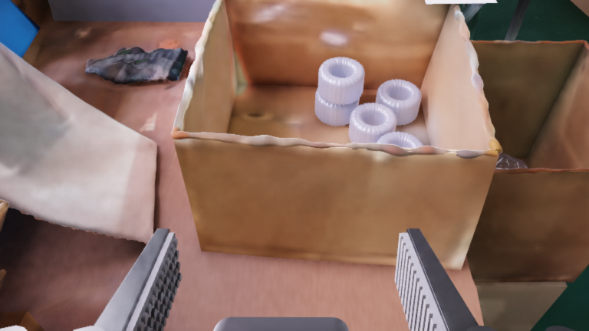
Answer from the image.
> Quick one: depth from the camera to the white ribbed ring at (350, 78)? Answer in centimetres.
About 67.1 centimetres
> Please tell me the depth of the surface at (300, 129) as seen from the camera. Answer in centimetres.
About 72.5 centimetres
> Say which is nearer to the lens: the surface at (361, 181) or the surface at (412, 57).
The surface at (361, 181)
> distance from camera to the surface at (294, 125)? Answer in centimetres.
About 73.0 centimetres
